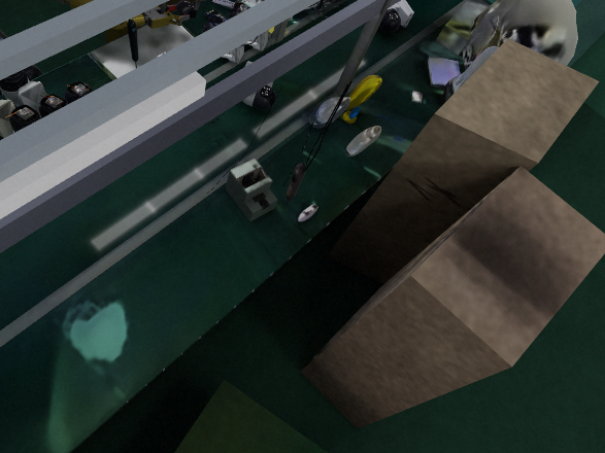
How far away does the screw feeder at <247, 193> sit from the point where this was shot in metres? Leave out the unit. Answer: 2.0
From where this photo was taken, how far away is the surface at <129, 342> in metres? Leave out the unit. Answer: 1.7
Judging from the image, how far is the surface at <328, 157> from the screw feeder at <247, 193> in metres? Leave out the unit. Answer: 0.5
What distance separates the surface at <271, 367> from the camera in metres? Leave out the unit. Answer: 2.6
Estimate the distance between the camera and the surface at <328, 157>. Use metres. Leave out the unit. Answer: 2.3
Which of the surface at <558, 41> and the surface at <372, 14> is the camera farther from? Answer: surface at <558, 41>
